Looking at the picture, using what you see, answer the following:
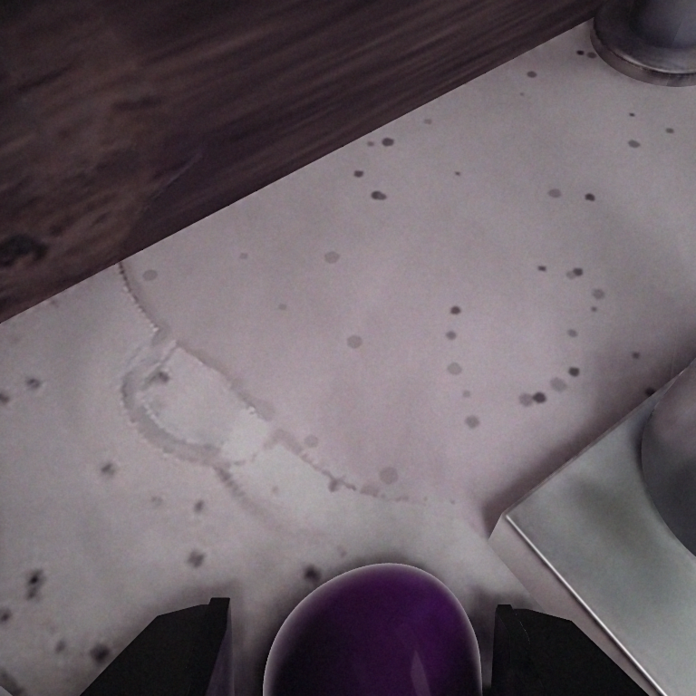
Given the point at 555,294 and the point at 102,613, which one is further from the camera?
the point at 555,294

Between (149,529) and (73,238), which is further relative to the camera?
(73,238)

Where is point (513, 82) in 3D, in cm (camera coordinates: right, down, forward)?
(5.1, -8.2, 22.2)

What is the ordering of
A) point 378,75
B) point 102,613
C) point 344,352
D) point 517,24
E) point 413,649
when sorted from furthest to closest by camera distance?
1. point 517,24
2. point 378,75
3. point 344,352
4. point 102,613
5. point 413,649

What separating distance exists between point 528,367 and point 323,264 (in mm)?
57

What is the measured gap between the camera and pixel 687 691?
0.380ft

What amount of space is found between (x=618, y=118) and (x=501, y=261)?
6.8 cm

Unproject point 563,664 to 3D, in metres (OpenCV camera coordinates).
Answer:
(0.031, 0.046, 0.105)

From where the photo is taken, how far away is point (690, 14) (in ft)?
0.696

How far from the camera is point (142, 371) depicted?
0.550ft

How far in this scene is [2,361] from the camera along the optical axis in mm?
169

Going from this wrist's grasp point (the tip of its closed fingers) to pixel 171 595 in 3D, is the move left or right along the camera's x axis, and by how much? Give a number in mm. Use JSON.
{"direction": "left", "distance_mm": 37}

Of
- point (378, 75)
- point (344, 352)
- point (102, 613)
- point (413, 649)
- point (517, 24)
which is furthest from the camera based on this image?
point (517, 24)

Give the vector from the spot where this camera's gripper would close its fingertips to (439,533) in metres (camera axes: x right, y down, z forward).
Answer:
(0.016, -0.016, 0.021)

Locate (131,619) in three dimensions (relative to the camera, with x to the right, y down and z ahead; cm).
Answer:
(-4.2, 5.2, 13.8)

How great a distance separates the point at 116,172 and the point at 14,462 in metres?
0.068

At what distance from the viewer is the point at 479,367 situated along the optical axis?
168 mm

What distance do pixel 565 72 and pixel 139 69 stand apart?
138 mm

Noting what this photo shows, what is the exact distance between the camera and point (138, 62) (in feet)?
0.486

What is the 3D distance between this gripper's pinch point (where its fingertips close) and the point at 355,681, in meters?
0.014

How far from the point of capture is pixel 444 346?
0.562 feet

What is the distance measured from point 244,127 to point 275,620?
0.115 m

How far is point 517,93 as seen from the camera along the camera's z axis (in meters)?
0.220

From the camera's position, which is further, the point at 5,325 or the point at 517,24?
the point at 517,24

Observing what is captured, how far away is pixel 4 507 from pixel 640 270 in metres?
0.159

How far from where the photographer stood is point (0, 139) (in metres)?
0.141
